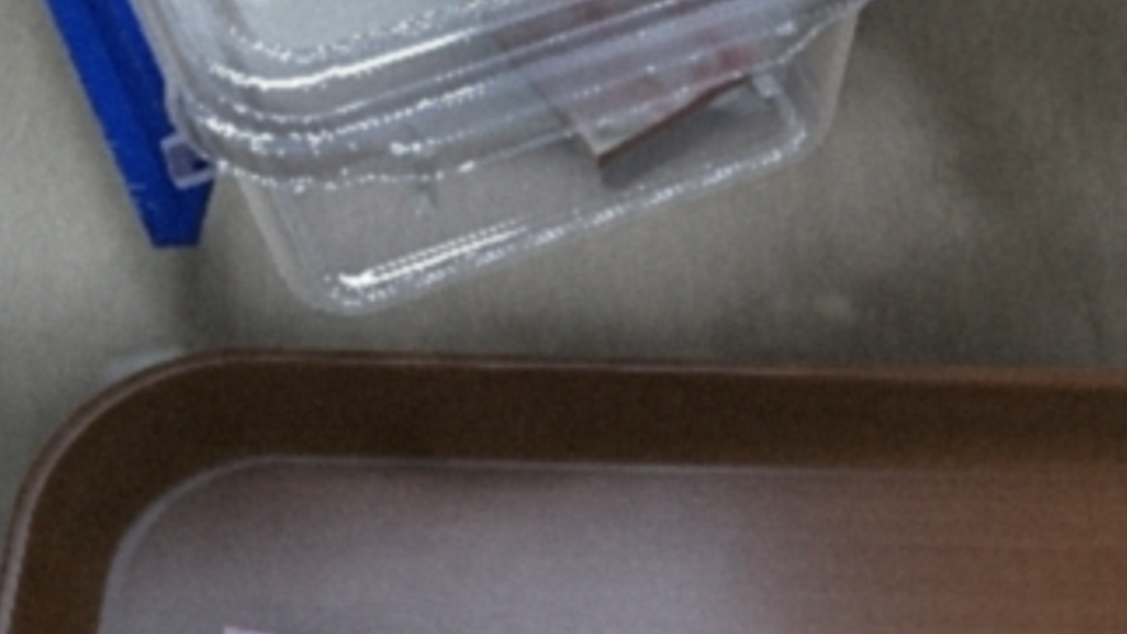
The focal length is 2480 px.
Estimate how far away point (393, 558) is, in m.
0.452
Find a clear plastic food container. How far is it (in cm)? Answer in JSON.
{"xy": [477, 187], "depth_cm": 45.8}
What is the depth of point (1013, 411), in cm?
46.6
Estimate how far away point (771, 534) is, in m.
0.458
